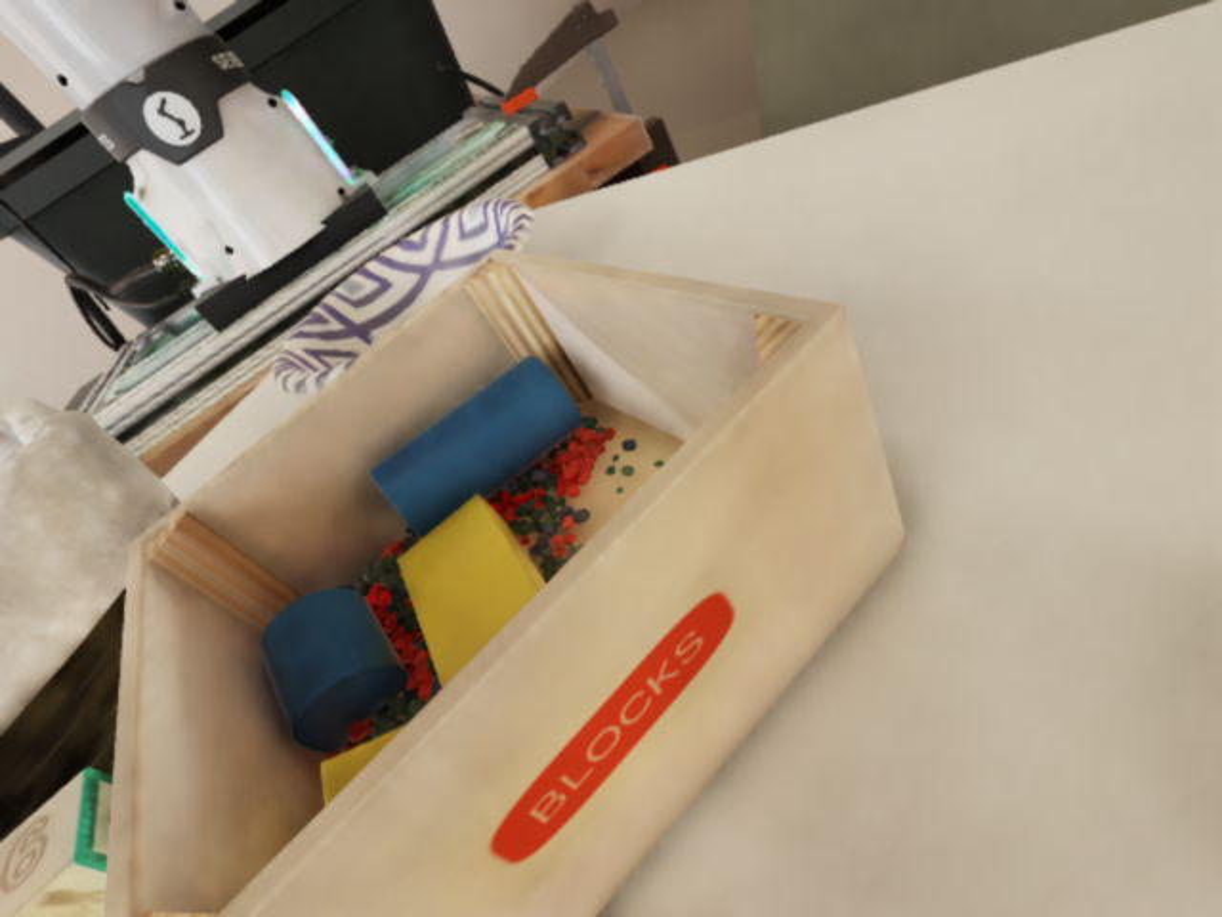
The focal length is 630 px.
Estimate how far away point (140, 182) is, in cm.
47.8
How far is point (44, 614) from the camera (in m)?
0.162
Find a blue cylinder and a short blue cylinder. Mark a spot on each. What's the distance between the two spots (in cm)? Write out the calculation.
Blue cylinder: pixel (455, 449), depth: about 18.0 cm
Short blue cylinder: pixel (319, 635), depth: about 15.4 cm
Offset across the image: about 5.3 cm
Depth offset = 18.0 - 15.4 = 2.6 cm
Straight-line distance = sqrt(offset across the image^2 + depth offset^2) = sqrt(5.3^2 + 2.6^2) = 5.9 cm
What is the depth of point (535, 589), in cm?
14.2
